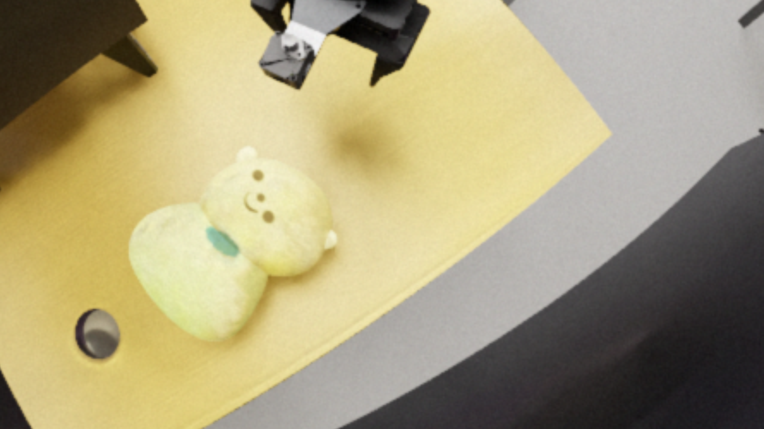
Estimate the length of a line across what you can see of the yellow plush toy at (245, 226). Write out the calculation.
Real size ~ 19.1 cm
Opposite edges: (156, 304), (305, 175)
Size in the image = sqrt((305 - 156)**2 + (304 - 175)**2) = 197 px
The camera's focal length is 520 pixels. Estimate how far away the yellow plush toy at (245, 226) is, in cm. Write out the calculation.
Distance from the camera = focal length * real size / size in the image = 520 * 19.1 / 197 = 50.4 cm
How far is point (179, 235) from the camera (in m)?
0.469
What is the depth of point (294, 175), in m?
0.498
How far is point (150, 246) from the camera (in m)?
0.470
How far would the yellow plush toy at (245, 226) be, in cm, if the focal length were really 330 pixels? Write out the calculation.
Distance from the camera = focal length * real size / size in the image = 330 * 19.1 / 197 = 32.0 cm
